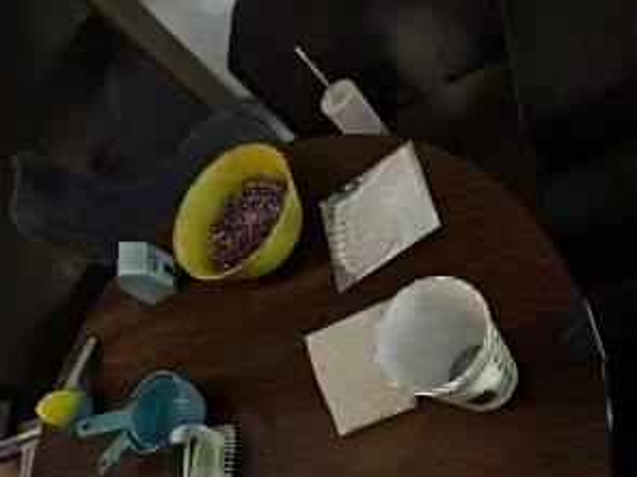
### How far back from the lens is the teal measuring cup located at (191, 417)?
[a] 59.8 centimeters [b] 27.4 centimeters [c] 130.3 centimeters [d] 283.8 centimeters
a

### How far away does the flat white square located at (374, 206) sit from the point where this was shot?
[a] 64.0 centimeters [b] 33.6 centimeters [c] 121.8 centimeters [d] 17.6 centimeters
a

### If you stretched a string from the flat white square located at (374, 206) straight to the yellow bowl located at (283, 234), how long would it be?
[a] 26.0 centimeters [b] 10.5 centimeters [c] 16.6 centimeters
b

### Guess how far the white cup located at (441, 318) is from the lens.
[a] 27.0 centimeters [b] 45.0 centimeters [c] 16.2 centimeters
b

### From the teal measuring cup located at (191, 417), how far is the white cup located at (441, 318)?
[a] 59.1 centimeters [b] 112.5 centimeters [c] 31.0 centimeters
c

